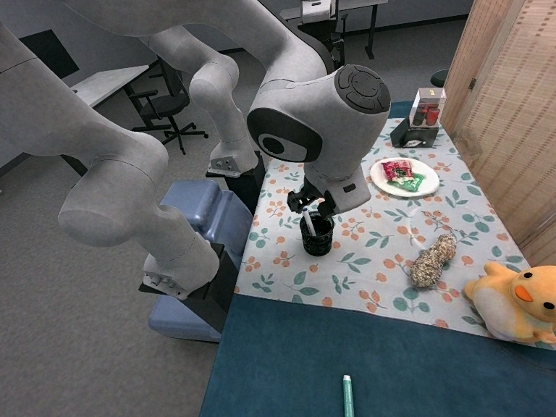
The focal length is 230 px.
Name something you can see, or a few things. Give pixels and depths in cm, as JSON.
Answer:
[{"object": "clear plastic box", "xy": [428, 111], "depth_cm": 81.0}, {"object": "black box", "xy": [404, 130], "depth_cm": 88.5}, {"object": "yellow plush toy", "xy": [520, 312], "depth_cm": 41.2}, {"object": "white plate", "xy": [418, 168], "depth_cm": 81.6}, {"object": "red snack packet", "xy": [398, 171], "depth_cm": 79.5}, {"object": "green snack packet", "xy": [415, 187], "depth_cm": 75.8}]

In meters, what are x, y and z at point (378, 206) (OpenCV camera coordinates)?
(0.323, -0.006, 0.735)

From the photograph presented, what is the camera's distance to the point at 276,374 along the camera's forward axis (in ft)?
1.57

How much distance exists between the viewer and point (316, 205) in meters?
0.78

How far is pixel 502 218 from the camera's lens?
1.13 metres

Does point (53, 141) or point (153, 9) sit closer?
point (153, 9)

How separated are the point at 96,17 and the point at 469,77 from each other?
1405mm

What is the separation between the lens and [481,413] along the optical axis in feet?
1.31

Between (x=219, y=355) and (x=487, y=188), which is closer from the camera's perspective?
(x=219, y=355)

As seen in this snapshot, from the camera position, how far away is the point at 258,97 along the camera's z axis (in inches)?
11.80

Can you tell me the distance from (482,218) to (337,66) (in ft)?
1.97

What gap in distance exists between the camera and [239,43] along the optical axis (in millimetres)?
327

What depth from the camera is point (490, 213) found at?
65.8 cm

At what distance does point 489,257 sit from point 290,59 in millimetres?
666

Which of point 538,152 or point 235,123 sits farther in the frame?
point 538,152

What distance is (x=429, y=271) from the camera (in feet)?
1.74

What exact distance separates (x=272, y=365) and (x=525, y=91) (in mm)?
1269

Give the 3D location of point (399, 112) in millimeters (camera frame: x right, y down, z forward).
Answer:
(584, -462, 1100)
